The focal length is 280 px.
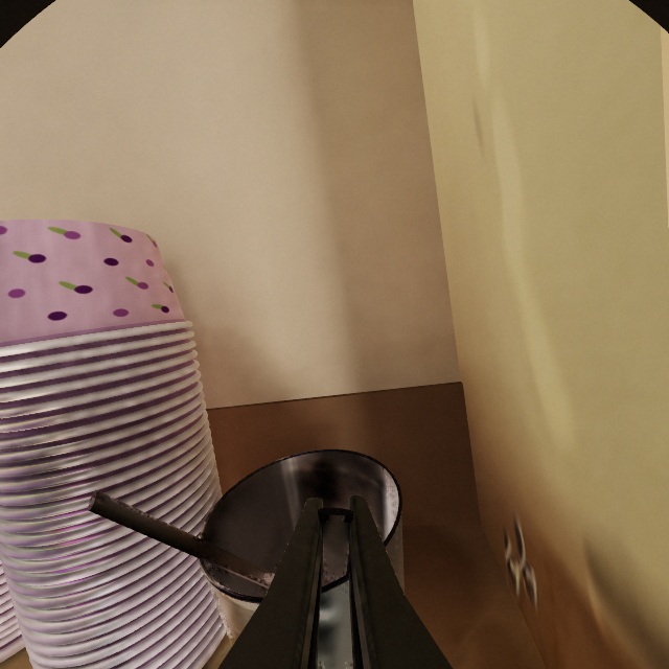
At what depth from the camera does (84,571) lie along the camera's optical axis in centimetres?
14.6

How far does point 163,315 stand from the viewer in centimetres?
17.8

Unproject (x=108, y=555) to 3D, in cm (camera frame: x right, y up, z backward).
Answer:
(-12.2, -11.9, -15.2)

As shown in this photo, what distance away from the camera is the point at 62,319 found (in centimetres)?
14.0

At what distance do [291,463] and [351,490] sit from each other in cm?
4.6

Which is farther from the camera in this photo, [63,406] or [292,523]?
[292,523]

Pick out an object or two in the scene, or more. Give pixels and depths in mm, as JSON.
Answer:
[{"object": "spatula", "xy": [110, 511], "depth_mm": 100}]

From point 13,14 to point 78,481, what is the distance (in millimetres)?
200

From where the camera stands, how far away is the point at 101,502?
10.1 cm

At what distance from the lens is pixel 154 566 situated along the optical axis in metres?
0.16

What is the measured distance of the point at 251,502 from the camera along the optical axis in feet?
0.59

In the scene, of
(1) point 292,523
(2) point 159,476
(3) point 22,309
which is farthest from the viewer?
(1) point 292,523

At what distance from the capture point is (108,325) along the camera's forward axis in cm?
15.0

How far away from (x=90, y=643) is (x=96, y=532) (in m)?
0.06

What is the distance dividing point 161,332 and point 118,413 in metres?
0.05

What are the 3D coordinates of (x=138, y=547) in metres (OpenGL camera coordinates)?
(-0.109, -0.119, -0.157)

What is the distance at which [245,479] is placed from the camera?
0.18 meters

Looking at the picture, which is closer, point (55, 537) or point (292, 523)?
point (55, 537)
